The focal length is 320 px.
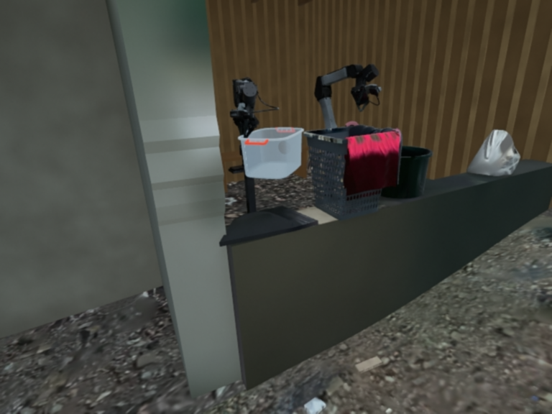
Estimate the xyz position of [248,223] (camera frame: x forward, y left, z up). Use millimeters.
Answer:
(1478, 128, -75)

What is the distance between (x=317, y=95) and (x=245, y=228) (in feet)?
3.248

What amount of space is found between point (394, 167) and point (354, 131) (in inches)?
12.47

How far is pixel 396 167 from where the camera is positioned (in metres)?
1.466

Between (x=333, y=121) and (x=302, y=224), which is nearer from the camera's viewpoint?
(x=302, y=224)

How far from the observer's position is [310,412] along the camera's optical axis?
1.439 m

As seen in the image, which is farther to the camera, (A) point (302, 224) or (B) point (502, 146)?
(B) point (502, 146)

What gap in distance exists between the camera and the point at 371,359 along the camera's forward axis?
1658 millimetres

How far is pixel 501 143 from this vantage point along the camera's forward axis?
193.5 cm

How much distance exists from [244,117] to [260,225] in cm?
48.0

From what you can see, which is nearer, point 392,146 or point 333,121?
point 392,146

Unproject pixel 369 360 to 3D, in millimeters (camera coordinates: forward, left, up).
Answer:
(1655, -487, -796)

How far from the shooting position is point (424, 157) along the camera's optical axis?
1656 millimetres

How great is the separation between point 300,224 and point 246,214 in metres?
0.295

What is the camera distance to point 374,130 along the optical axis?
1.554m

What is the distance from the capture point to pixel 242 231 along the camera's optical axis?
4.589 feet

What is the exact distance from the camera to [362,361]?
1.657 meters
